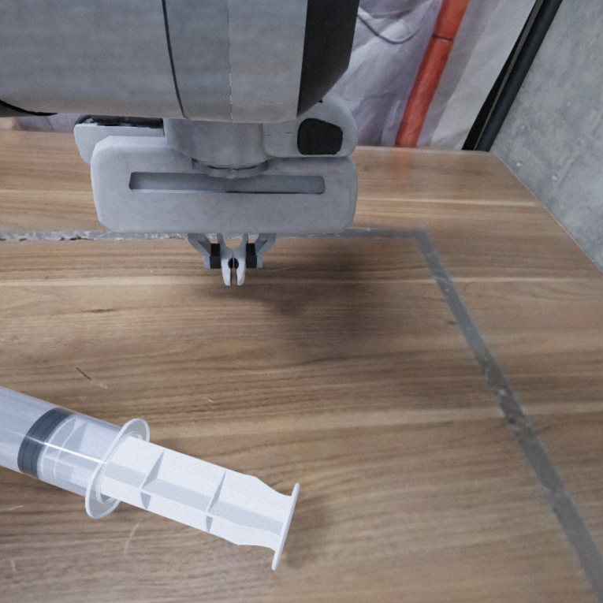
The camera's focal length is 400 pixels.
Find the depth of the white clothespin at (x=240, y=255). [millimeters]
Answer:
365mm
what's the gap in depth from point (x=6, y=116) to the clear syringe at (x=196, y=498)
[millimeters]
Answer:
94mm
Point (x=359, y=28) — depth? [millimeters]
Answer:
582mm
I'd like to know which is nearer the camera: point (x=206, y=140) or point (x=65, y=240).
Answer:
point (x=206, y=140)
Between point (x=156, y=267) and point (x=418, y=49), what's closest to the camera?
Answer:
point (x=156, y=267)
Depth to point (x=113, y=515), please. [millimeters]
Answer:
277mm
